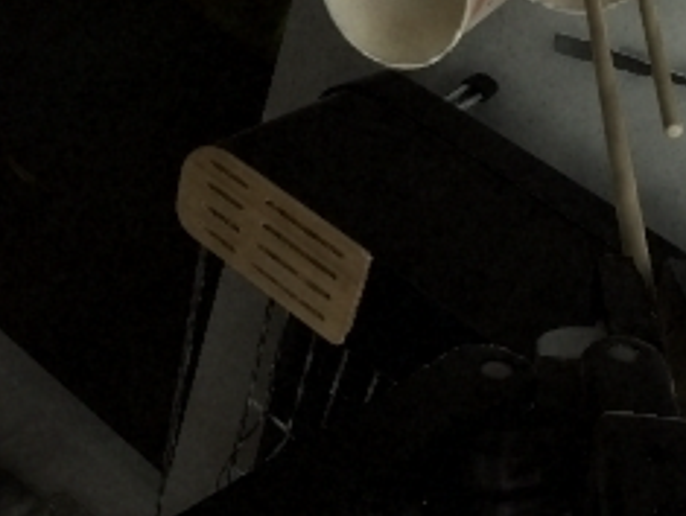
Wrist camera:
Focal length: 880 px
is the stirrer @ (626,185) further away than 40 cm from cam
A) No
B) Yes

A)

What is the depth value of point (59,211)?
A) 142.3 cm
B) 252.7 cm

A)

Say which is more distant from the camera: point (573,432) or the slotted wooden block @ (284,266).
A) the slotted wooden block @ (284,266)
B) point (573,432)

A)

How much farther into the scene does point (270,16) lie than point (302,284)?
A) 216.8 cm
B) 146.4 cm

B)

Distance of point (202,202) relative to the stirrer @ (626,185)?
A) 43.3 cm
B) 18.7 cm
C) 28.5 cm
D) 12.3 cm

C)

